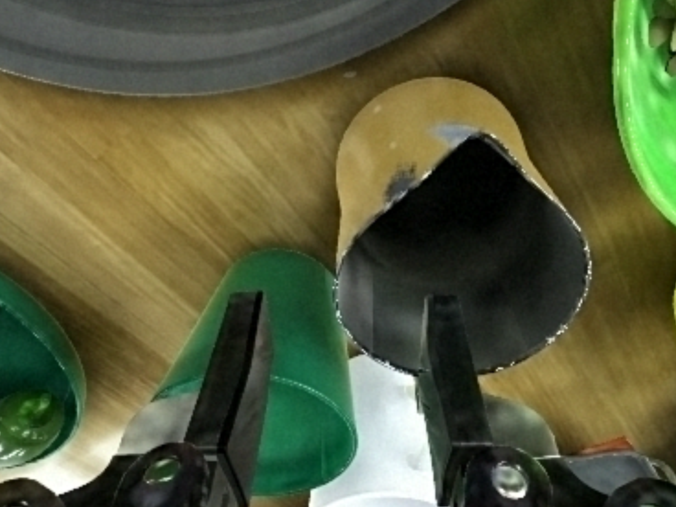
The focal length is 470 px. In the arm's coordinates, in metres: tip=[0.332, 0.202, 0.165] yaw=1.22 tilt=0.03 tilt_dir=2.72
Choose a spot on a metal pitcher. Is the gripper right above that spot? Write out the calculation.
Metal pitcher: pixel (439, 210)
Spot straight below the gripper: (353, 151)
Error right in the image ~ 0.037 m
Error up in the image ~ -0.027 m
Image right, in the arm's axes = (cos(yaw), sin(yaw)) = (cos(1.22), sin(1.22)) = (0.344, 0.939)
Image up, in the arm's axes = (-sin(yaw), cos(yaw)) = (-0.939, 0.344)
Move = error right * image right + error up * image up = 0.037 * (0.344, 0.939) + (-0.027) * (-0.939, 0.344) = (0.038, 0.025) m
New position = tip + move = (0.332, 0.202) + (0.038, 0.025) = (0.370, 0.227) m
Distance to move = sqrt(0.038**2 + 0.025**2) = 0.045 m
Lined up (within 0.02 m)? 0.045 >= 0.02, so no
